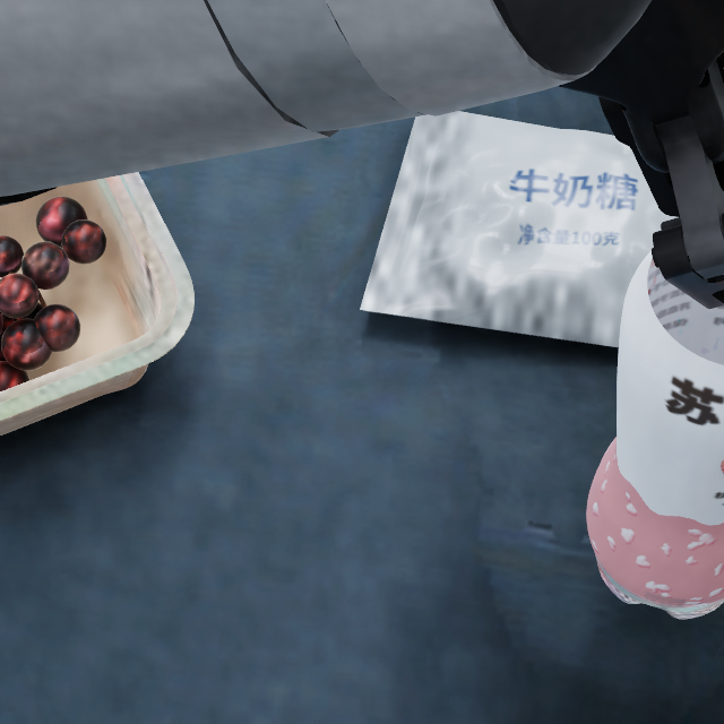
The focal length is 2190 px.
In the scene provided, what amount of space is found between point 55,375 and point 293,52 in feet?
1.581

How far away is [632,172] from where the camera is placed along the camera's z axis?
887mm

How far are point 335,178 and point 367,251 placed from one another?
41mm

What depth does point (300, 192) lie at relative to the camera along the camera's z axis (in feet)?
3.049

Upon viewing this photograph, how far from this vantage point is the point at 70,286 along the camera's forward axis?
902 mm

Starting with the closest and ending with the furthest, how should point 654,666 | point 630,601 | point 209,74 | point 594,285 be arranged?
1. point 209,74
2. point 630,601
3. point 654,666
4. point 594,285

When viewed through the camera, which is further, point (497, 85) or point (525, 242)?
point (525, 242)

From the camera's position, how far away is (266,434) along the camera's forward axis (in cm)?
86.5

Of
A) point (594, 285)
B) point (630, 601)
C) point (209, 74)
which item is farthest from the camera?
point (594, 285)

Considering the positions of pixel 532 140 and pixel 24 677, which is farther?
pixel 532 140

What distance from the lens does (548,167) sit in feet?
2.922

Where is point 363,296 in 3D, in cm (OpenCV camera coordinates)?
(0.1, -2.6, 87.6)

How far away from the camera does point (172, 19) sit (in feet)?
1.139

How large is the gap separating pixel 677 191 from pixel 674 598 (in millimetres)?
253

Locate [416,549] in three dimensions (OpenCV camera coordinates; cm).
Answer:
(2.1, 7.2, 83.7)

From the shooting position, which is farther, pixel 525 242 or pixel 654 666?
pixel 525 242

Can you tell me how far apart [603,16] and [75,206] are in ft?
1.790

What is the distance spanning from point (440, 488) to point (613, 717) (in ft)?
0.375

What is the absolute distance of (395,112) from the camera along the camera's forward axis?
36.7 cm

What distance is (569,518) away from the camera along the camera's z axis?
84.4 cm

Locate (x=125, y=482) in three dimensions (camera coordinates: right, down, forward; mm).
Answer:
(-93, 47, 853)

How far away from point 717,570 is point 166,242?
0.828 feet

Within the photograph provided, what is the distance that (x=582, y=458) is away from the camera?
859mm
